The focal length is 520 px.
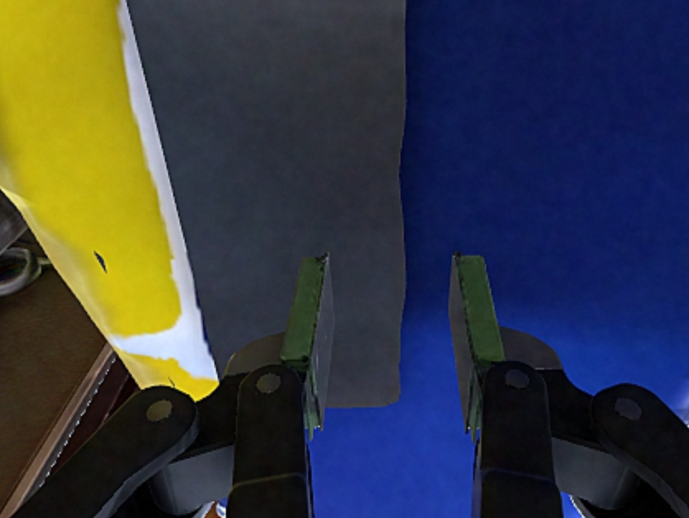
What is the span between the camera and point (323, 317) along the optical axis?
13.0cm

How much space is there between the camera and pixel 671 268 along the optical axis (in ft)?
0.608

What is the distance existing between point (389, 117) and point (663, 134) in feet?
0.290

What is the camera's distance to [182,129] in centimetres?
15.8

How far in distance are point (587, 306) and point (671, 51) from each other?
0.326 ft

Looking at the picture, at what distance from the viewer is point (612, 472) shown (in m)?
0.096

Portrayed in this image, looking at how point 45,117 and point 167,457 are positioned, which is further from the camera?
point 45,117

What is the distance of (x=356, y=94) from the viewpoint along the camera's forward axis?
0.474 ft

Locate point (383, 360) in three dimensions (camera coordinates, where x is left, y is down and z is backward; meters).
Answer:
(-0.017, 0.038, -0.211)

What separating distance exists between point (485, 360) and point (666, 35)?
0.359ft

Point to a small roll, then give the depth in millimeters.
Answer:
(30,256), 608 millimeters

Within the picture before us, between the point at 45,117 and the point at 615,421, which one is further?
the point at 45,117

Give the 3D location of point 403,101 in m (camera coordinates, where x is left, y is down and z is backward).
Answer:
(-0.018, -0.046, -0.145)

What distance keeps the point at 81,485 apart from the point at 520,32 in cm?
14.3

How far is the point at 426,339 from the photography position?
216 mm

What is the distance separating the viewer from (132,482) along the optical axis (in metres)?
0.094

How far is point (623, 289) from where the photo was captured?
0.193m
